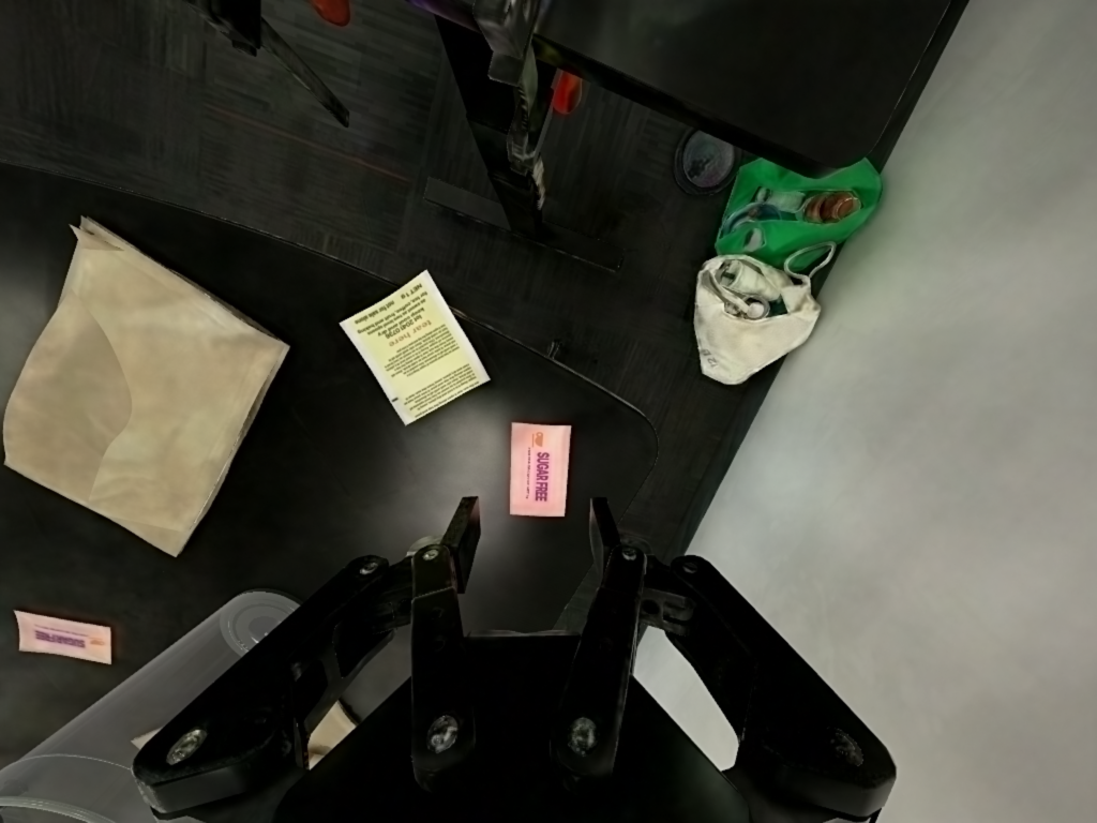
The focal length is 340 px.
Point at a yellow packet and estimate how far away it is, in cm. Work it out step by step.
Position in the image: (426, 346)
Edge pixels: (384, 299), (447, 402)
Size in pixels = sqrt((447 - 384)**2 + (402 - 299)**2) = 121 px
Real size ~ 6.3 cm
Distance = focal length * real size / size in pixels = 340 * 6.3 / 121 = 17.7 cm
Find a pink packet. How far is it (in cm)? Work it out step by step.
Position in the image: (534, 447)
Edge pixels: (511, 468), (567, 471)
Size in pixels = sqrt((567 - 511)**2 + (471 - 468)**2) = 56 px
Real size ~ 3.5 cm
Distance = focal length * real size / size in pixels = 340 * 3.5 / 56 = 21.2 cm
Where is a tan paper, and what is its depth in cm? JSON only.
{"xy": [56, 430], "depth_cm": 19.5}
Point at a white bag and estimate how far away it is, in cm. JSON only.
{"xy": [768, 302], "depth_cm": 101.4}
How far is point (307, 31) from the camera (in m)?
0.944
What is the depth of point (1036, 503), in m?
0.475
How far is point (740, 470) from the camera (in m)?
1.089
